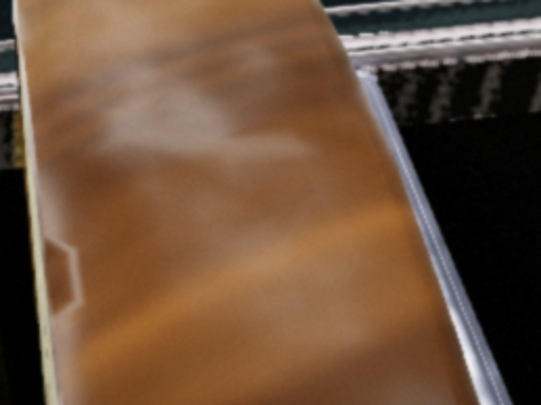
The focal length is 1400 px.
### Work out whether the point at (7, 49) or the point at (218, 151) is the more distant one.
The point at (7, 49)

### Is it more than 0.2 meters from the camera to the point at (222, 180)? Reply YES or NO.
NO

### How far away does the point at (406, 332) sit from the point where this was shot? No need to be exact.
0.08 meters

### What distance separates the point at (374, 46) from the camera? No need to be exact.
0.16 meters

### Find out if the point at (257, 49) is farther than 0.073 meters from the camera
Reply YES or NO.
YES

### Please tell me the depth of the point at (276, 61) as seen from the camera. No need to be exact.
0.10 meters

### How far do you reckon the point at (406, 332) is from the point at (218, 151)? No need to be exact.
0.02 meters

